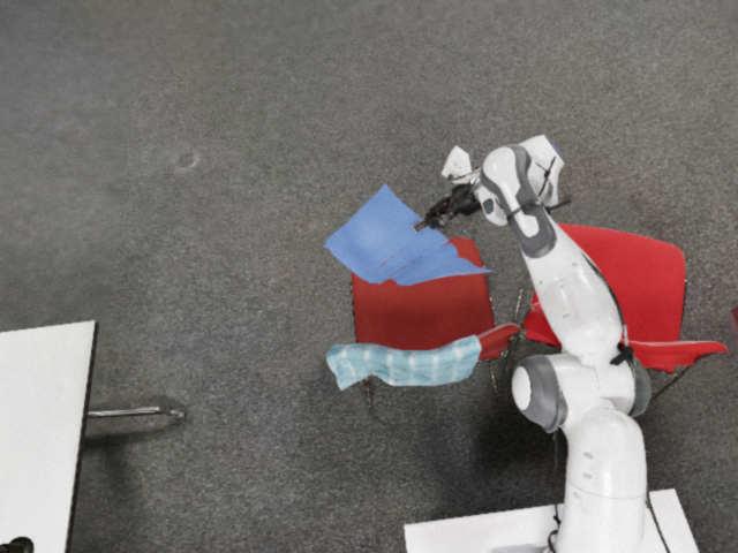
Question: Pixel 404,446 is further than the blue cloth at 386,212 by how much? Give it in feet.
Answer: 2.4 feet

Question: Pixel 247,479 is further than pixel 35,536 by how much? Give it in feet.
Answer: 2.4 feet

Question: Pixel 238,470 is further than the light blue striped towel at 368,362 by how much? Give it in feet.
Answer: 2.1 feet

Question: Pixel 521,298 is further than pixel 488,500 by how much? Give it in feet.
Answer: 1.0 feet

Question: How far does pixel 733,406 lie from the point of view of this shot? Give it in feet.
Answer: 6.5 feet

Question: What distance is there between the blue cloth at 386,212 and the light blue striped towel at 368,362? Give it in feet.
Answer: 1.3 feet

